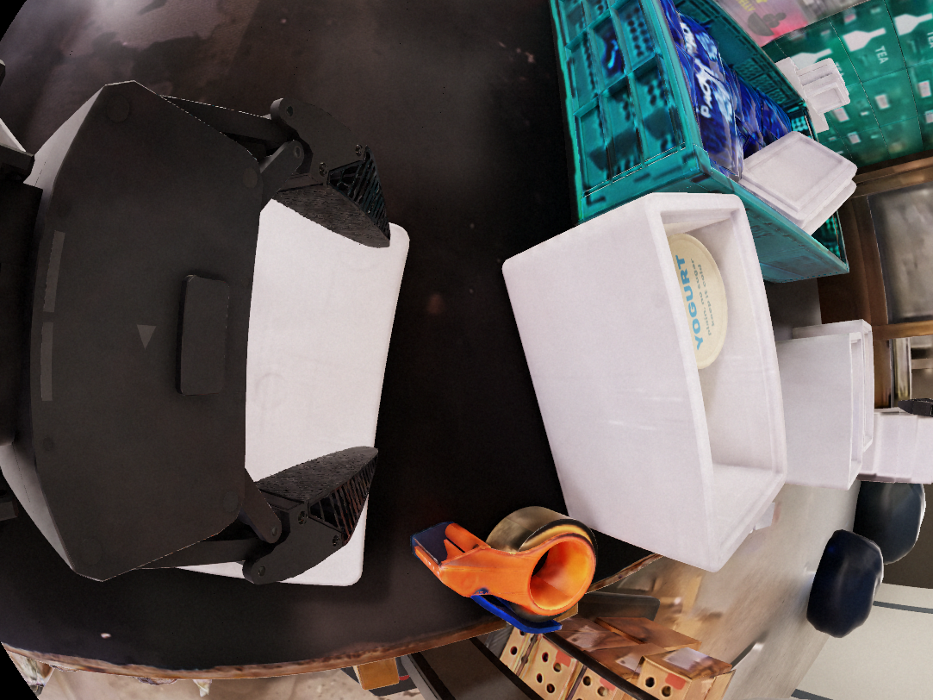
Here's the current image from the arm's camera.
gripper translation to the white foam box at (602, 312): right by 0.111 m; up by 0.027 m; forward by 0.102 m
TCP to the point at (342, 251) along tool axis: 0.062 m
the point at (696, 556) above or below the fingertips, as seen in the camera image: below
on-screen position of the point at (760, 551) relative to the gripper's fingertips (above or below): below
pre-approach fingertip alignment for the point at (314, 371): left by 0.084 m; down by 0.015 m
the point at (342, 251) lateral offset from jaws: left by 0.073 m
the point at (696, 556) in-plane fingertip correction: right by 0.189 m; down by 0.158 m
